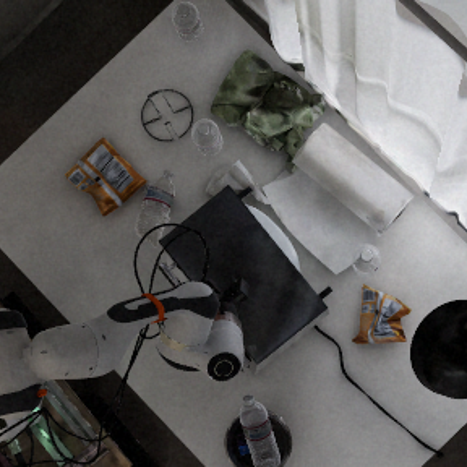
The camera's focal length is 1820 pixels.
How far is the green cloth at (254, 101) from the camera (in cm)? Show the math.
Physical size ≈ 22.7 cm
Opposite edges: (222, 81), (303, 132)
Size in the image = √((303 − 222)² + (132 − 81)²) = 96 px
Distance from the camera = focal length × physical size ÷ size in the image = 1820 × 22.7 ÷ 96 = 430.4 cm
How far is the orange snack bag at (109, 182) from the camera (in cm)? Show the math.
Physical size ≈ 14.5 cm
Opposite edges: (82, 155), (126, 199)
Size in the image = √((126 − 82)² + (199 − 155)²) = 62 px
Distance from the camera = focal length × physical size ÷ size in the image = 1820 × 14.5 ÷ 62 = 425.6 cm
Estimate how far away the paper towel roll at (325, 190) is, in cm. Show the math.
Physical size ≈ 27.1 cm
Opposite edges: (292, 160), (377, 237)
Size in the image = √((377 − 292)² + (237 − 160)²) = 115 px
Distance from the camera = focal length × physical size ÷ size in the image = 1820 × 27.1 ÷ 115 = 428.9 cm
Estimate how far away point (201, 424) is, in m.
4.25
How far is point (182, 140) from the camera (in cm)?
433.1
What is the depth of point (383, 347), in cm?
423.3
